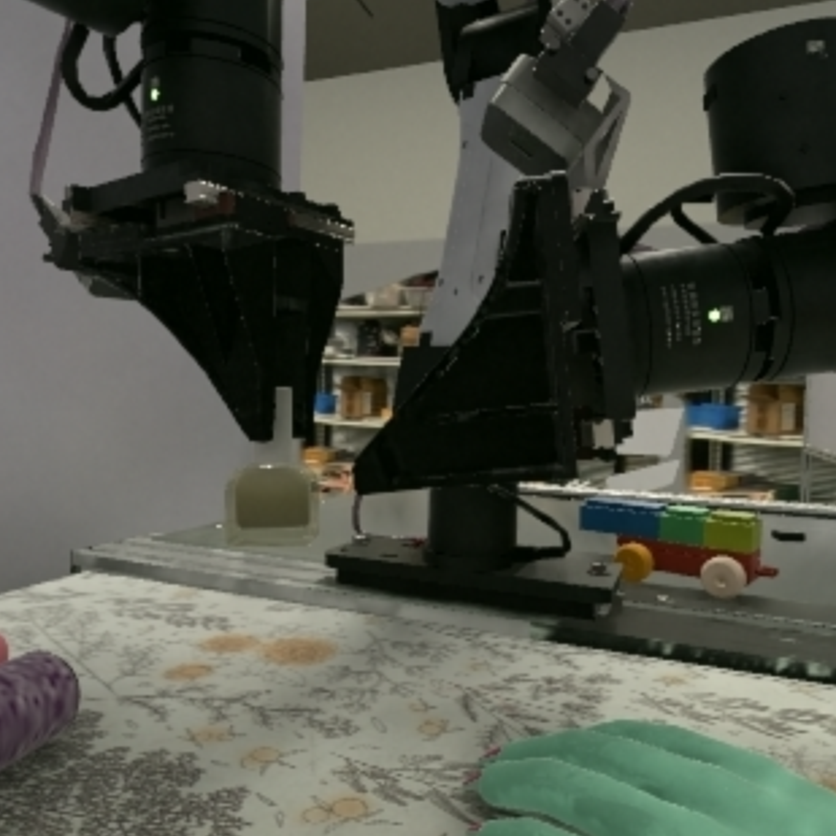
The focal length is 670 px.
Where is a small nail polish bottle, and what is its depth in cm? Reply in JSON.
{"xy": [285, 496], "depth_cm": 26.3}
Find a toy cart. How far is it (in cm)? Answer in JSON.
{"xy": [653, 528], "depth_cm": 49.4}
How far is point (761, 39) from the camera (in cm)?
24.1
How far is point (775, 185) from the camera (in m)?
0.235
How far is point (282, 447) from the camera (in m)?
0.266
